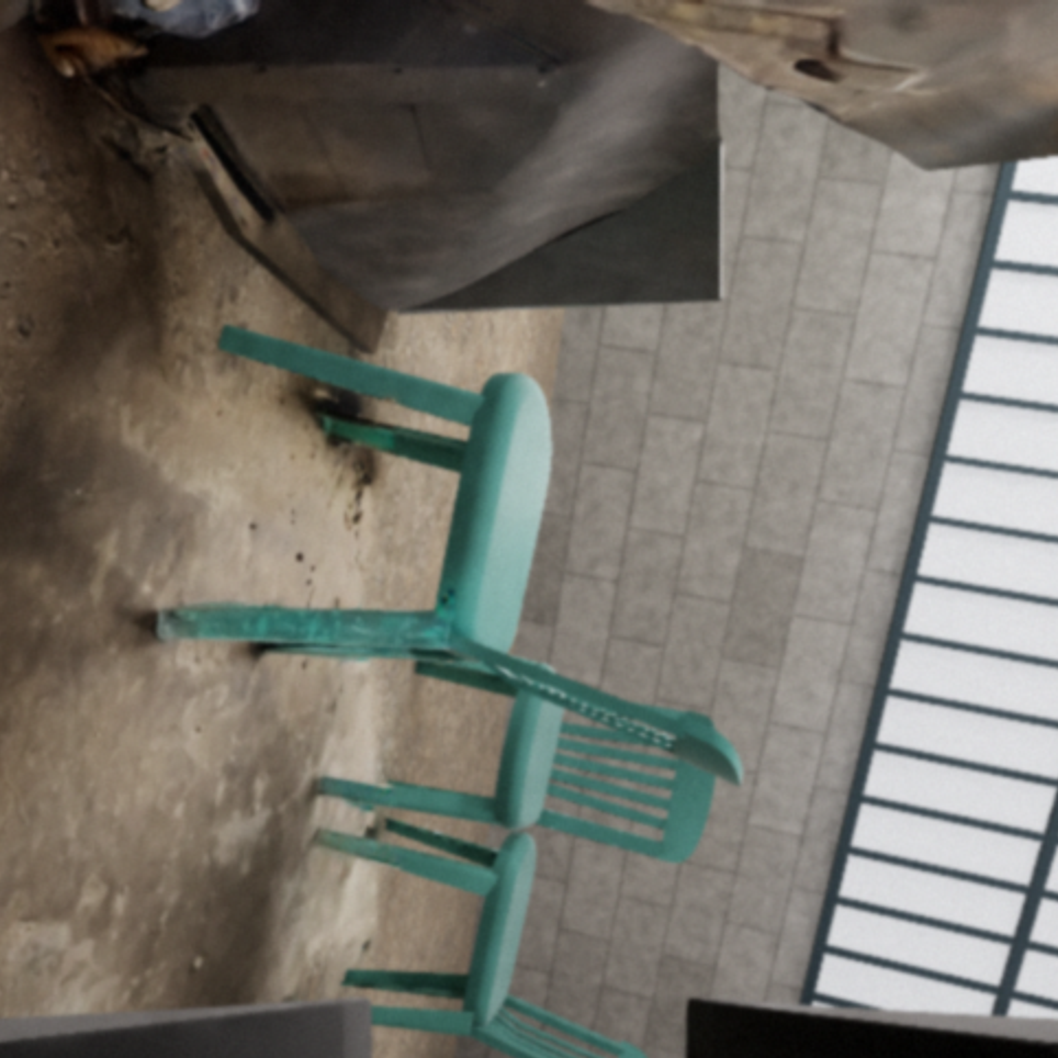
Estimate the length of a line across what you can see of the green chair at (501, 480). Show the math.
Real span ≈ 39.2 cm
Edges: (454, 660), (529, 377)
Apparent span = √((529 − 454)² + (660 − 377)²) = 293 px
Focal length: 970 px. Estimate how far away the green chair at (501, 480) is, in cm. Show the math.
Depth = focal length × real span ÷ apparent span = 970 × 39.2 ÷ 293 = 129.8 cm
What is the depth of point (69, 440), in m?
1.039
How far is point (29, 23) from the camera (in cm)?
86.6
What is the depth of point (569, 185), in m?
1.282
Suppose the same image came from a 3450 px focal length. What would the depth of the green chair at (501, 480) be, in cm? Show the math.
Depth = focal length × real span ÷ apparent span = 3450 × 39.2 ÷ 293 = 461.6 cm
